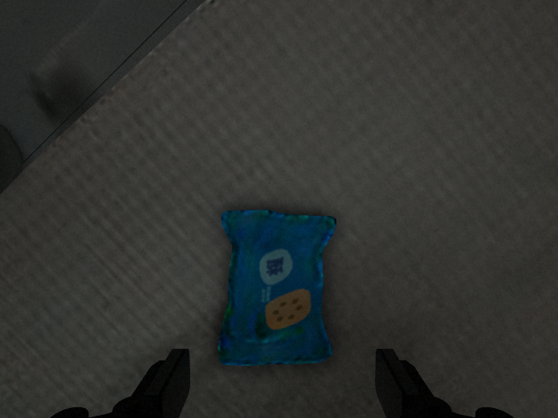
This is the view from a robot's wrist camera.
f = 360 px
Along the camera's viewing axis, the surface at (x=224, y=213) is 232 mm out.
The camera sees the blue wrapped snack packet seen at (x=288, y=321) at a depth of 231 mm.
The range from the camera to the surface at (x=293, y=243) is 229 mm.
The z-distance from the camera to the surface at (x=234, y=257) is 237 mm.
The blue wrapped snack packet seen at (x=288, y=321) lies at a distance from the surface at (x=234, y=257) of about 54 mm.
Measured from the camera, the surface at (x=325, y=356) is 242 mm away.
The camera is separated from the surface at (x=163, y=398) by 132 mm.
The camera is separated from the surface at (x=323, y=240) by 233 mm.
